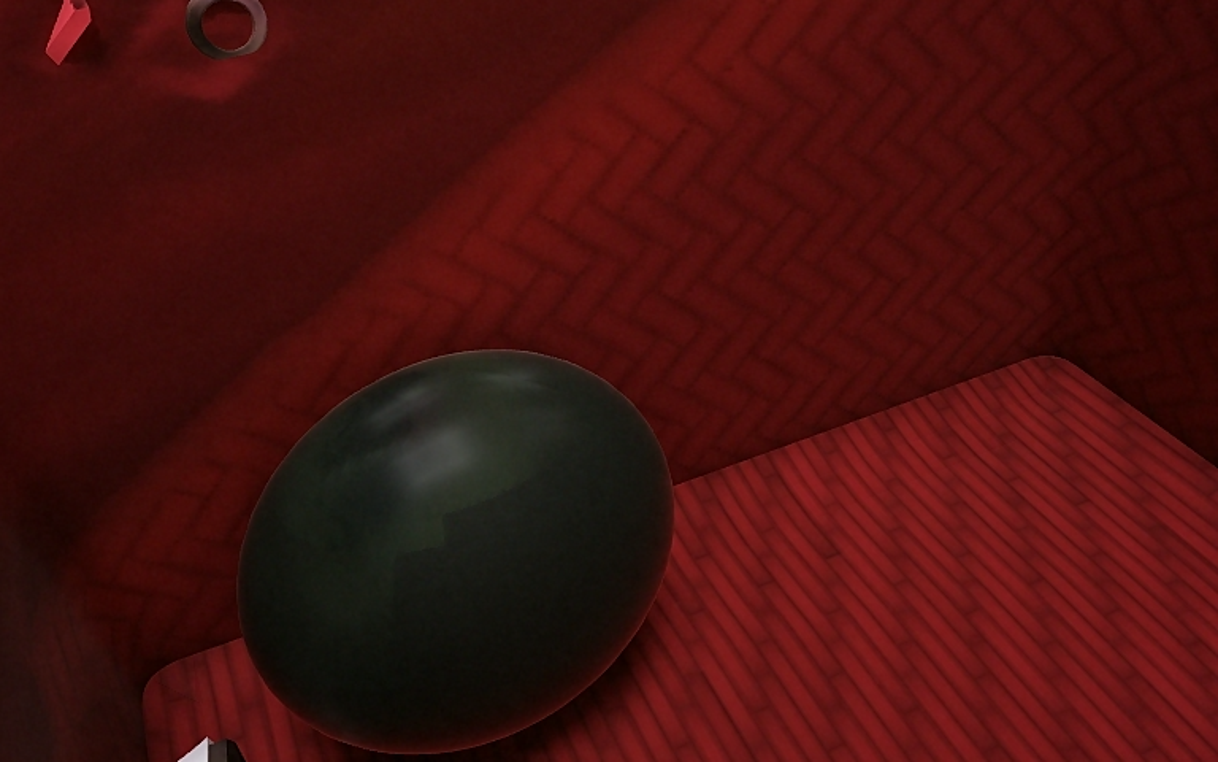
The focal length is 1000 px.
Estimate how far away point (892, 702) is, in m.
0.190
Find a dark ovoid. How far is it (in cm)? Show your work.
Location: (473, 546)
Opposite edges: (249, 655), (661, 449)
Size in the image = sqrt((661 - 249)^2 + (655 - 449)^2) = 461 px
Real size ≈ 7.0 cm
Distance = focal length * real size / size in the image = 1000 * 7.0 / 461 = 15.2 cm
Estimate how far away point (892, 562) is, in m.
0.215
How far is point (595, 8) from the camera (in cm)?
16.9
